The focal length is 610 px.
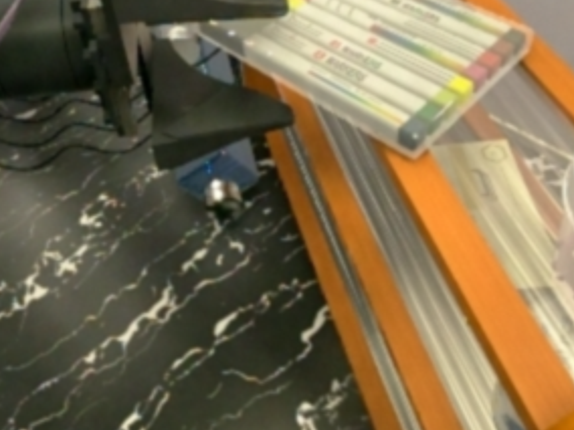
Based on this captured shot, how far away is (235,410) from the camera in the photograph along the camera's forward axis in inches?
19.57

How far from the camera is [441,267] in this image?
0.229 m

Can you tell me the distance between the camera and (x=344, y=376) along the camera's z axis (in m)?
0.508

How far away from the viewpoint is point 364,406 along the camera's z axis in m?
0.492

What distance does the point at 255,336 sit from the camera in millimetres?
533

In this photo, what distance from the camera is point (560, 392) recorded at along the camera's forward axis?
193 millimetres

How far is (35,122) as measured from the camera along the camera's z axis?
2.299 ft

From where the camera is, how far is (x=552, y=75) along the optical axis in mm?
282

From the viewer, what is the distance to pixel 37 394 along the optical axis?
0.515 metres
